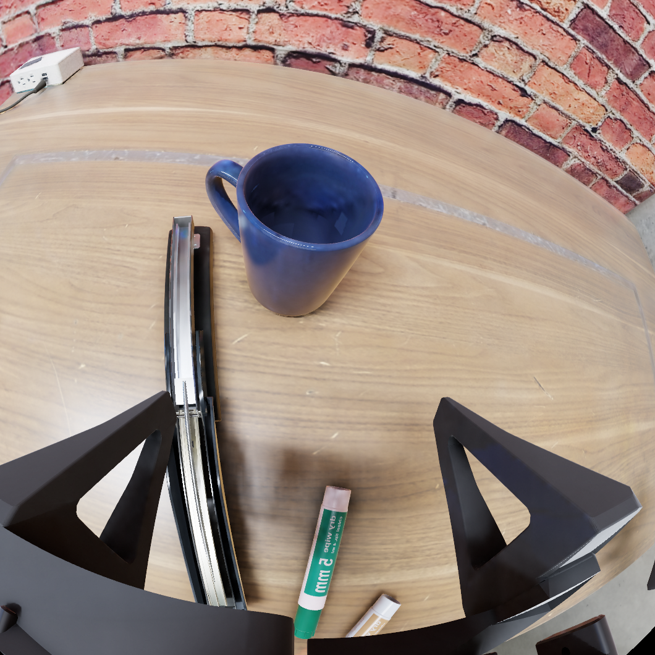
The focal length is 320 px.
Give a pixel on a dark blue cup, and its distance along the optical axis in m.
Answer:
[311,194], 0.207 m

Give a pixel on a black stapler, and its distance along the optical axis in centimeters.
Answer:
[190,398], 17.6 centimeters

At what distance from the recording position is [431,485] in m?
0.22

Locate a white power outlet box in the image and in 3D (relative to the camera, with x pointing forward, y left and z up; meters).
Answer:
[50,75], at (0.261, 0.462, 0.419)

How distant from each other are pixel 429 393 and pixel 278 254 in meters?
0.17

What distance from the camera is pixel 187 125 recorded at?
11.53 inches

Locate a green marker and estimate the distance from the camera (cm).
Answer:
(315, 599), 15.7 cm

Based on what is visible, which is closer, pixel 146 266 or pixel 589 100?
pixel 146 266

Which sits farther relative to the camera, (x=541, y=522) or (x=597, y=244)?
(x=597, y=244)

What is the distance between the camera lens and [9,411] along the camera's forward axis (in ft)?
0.51

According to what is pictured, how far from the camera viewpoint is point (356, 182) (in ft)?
0.59

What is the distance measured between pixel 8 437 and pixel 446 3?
0.70 metres

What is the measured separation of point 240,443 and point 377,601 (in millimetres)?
158

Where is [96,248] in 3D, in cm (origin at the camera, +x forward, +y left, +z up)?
(22.1, 20.1, 6.7)

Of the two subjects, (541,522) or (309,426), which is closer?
(541,522)

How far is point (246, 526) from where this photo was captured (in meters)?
0.18

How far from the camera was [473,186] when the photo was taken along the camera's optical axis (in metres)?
0.36

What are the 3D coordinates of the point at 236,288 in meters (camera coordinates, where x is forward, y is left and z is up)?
(0.239, 0.070, 0.030)

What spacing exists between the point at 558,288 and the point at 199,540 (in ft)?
1.48

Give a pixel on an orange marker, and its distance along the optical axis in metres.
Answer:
(374, 622), 0.157 metres

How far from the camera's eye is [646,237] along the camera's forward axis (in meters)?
0.52

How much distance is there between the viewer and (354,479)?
20.9 centimetres
